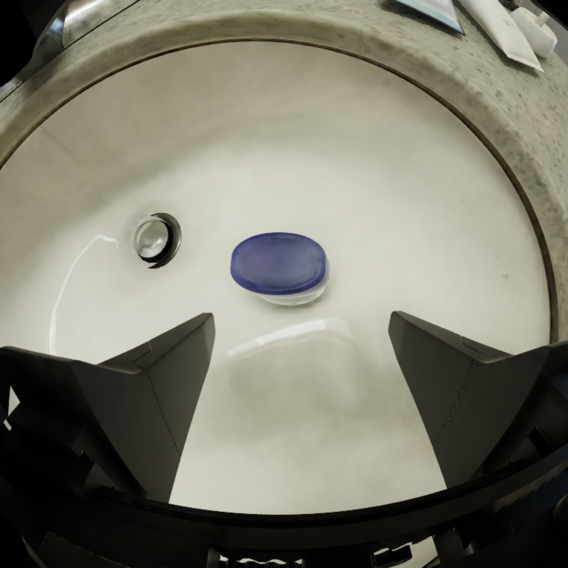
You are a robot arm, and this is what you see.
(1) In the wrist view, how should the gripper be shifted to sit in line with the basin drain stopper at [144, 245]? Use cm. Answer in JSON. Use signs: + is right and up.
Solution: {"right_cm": -12.8, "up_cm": 1.0}
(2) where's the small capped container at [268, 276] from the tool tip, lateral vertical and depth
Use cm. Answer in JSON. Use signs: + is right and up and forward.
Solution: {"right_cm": -1.6, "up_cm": 0.7, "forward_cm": 4.1}
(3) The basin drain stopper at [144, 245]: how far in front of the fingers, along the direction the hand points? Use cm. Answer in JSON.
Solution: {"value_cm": 11.6}
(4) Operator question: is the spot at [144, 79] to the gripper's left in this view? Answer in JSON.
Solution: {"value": true}
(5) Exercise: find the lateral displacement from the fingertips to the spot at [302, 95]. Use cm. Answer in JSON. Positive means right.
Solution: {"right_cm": 0.6}
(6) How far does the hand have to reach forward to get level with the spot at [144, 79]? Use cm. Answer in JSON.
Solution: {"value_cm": 7.5}
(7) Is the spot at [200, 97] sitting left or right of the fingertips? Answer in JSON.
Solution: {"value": "left"}
